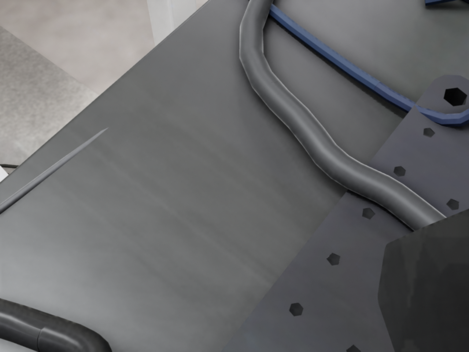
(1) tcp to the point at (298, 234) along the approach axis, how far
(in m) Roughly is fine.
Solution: Still 0.12 meters.
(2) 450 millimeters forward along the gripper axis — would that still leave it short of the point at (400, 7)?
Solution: nope
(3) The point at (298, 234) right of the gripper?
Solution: yep
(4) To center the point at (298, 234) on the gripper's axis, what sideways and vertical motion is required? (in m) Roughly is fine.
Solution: You'd move 0.03 meters to the right and 0.08 meters down.
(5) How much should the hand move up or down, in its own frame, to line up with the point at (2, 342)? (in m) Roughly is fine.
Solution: You'd move 0.10 meters down.
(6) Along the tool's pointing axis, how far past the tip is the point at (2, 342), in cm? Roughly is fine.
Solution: Around 9 centimeters to go.
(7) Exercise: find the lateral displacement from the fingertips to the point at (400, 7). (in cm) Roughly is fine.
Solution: Should be 10 centimeters to the right.
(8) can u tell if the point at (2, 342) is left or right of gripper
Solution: Hmm, left.
